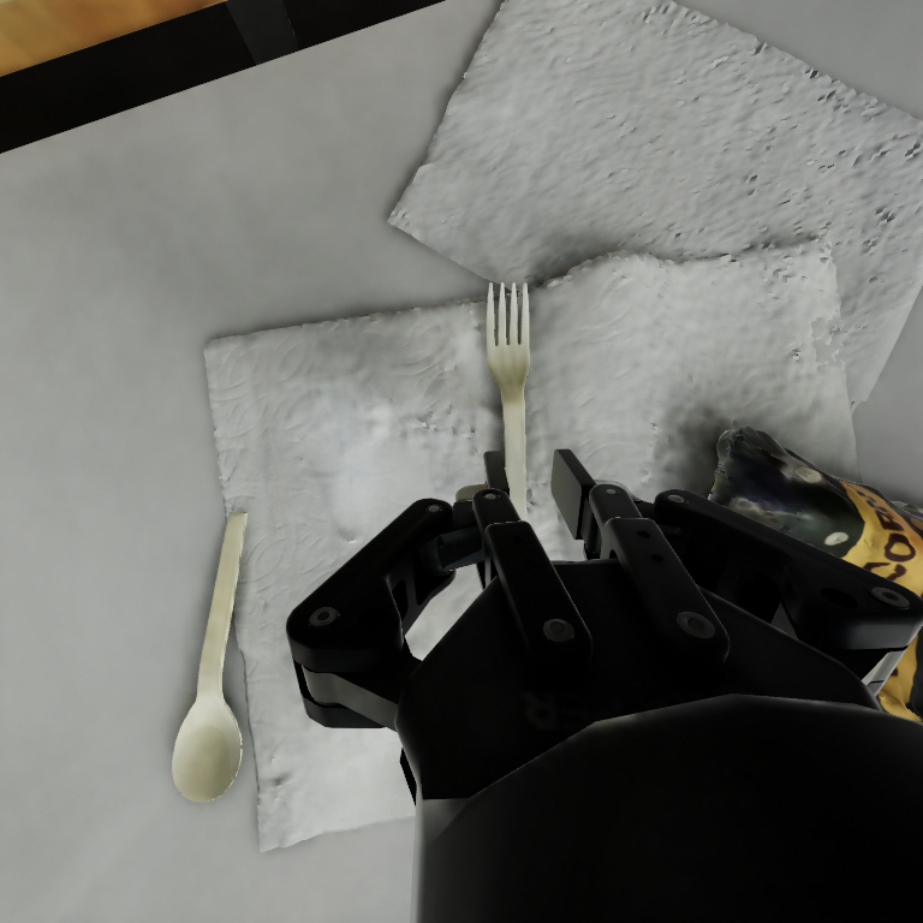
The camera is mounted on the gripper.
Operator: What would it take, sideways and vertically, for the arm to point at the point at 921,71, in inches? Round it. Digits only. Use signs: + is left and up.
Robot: -9, 7
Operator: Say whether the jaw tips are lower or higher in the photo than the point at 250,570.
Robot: higher
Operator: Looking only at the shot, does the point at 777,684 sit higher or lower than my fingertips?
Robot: lower
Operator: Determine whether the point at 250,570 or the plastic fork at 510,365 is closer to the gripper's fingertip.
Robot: plastic fork
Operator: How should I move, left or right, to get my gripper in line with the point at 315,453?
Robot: left
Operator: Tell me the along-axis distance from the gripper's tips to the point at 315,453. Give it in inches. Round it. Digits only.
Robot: 2
